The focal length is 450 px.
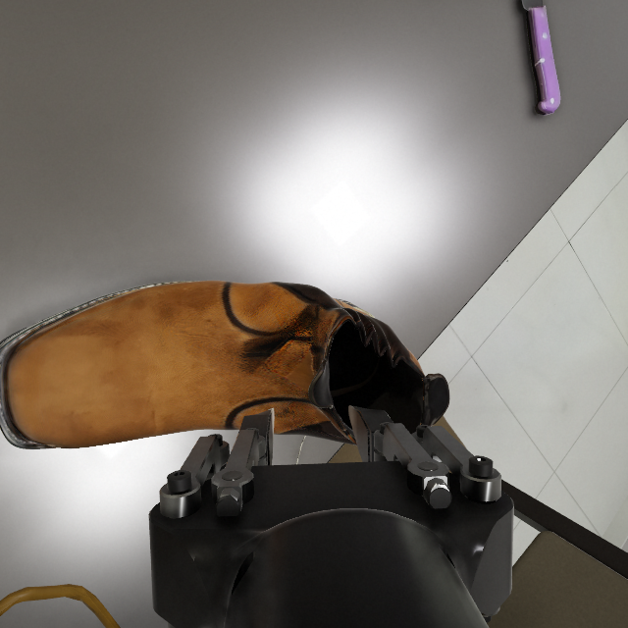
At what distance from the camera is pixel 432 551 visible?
82 millimetres

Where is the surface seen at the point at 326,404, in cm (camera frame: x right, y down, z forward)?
(0.7, 5.1, 25.5)

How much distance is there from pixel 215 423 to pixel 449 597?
0.862 ft

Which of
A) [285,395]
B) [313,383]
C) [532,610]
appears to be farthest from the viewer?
[532,610]

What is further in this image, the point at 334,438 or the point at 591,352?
the point at 591,352

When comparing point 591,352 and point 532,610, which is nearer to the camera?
point 532,610

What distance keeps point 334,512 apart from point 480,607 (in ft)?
0.156

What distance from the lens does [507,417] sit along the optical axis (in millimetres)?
1564

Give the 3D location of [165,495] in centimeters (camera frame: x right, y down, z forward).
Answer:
(-3.6, 4.4, 10.9)

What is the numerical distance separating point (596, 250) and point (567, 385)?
0.526 meters

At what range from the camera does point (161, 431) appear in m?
0.319

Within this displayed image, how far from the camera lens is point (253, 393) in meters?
0.296

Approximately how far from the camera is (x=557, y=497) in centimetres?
168.0

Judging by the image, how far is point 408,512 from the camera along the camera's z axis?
0.110 meters

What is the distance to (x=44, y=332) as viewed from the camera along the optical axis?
28.5 cm

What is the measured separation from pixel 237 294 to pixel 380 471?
205 mm

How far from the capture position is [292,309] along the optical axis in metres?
0.289

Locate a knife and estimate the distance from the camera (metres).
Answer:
(538, 50), 0.502 metres
